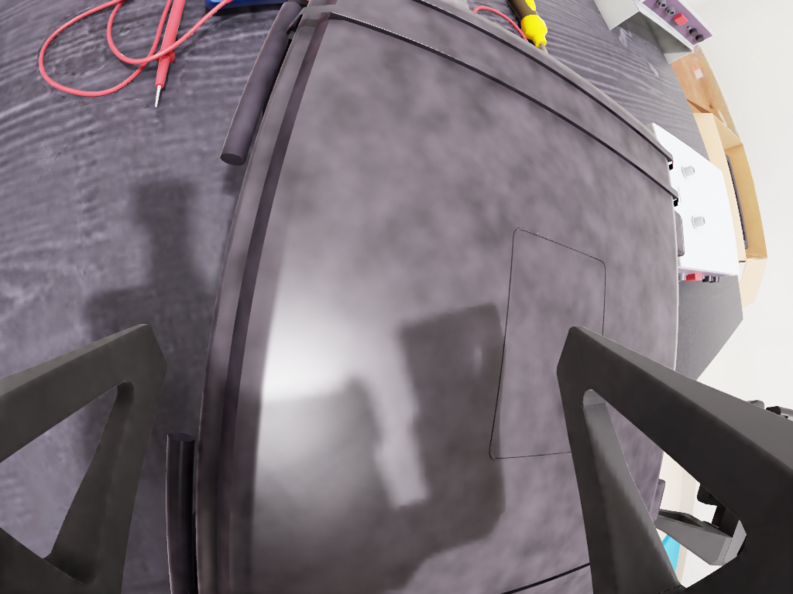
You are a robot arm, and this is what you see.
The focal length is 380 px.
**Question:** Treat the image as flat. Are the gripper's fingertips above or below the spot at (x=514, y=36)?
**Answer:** Below.

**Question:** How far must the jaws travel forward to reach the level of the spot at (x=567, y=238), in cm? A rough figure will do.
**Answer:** 5 cm.

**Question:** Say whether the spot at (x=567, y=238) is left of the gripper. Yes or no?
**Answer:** No.

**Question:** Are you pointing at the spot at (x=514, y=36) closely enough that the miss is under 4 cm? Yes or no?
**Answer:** No.

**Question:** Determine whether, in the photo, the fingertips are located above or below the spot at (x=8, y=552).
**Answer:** Above.

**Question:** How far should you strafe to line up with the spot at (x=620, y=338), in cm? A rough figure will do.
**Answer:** Right 10 cm.

